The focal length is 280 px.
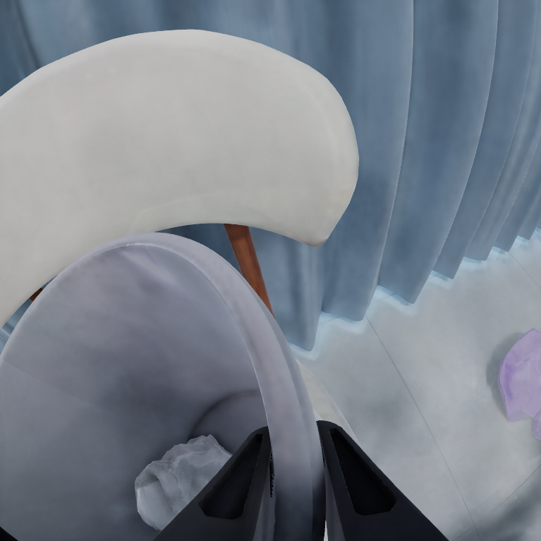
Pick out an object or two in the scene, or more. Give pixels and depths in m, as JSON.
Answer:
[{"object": "curtain", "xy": [454, 179], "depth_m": 0.488}]

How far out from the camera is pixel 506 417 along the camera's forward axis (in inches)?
21.58

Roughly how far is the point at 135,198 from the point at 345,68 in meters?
0.33

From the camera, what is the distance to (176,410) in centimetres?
26.7

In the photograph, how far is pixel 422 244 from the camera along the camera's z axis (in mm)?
664

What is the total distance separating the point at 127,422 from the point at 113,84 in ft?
0.98

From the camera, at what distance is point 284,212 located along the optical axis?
0.747ft

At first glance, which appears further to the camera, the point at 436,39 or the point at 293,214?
the point at 436,39

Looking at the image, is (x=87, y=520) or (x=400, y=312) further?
(x=400, y=312)

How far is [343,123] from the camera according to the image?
0.496 feet

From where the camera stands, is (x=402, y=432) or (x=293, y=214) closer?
(x=293, y=214)

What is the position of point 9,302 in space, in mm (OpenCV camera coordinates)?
(-311, 38, 229)

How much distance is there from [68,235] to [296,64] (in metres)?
0.28

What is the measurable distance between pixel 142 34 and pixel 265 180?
0.521 feet

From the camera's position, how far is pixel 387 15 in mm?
235

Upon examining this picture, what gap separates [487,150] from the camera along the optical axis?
51.8cm

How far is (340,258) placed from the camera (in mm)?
639

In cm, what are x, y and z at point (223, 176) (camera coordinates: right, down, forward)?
(-4.0, -8.0, 22.7)
